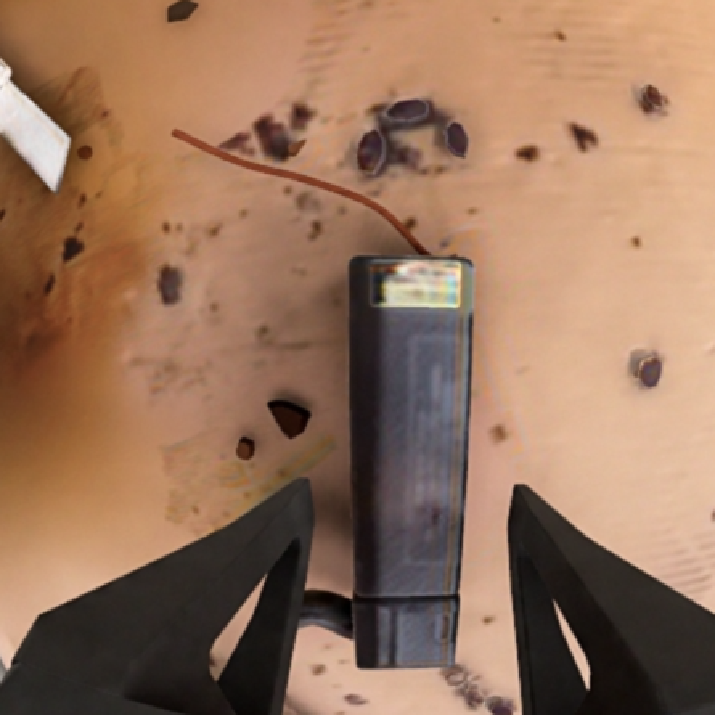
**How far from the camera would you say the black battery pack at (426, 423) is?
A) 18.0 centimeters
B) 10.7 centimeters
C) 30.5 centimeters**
B

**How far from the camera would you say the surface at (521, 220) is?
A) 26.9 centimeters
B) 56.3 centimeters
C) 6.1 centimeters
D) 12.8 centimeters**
D

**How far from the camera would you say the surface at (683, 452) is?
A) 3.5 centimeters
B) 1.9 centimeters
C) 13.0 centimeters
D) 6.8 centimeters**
C

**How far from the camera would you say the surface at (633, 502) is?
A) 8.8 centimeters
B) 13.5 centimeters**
B

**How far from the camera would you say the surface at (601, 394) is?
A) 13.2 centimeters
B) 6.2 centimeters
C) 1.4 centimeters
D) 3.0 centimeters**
A

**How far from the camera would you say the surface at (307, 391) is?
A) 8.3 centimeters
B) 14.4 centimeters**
B

